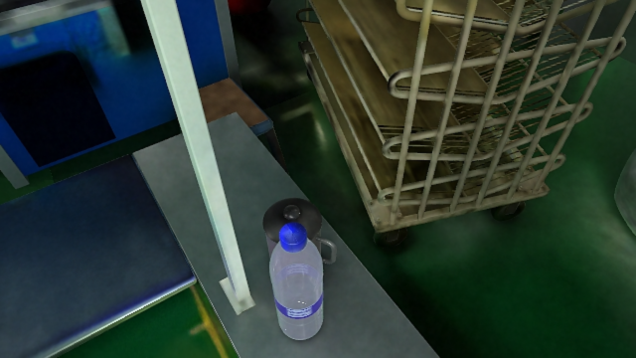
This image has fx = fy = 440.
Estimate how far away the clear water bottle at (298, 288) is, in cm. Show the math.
True size: about 6.4 cm
Edge pixels: (272, 288), (322, 288)
Size in the image = 322 - 272 = 50 px
Distance = focal length * true size / size in the image = 440 * 6.4 / 50 = 56.3 cm
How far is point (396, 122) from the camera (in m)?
1.305
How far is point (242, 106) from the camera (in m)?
1.379
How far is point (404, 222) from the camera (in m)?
1.426
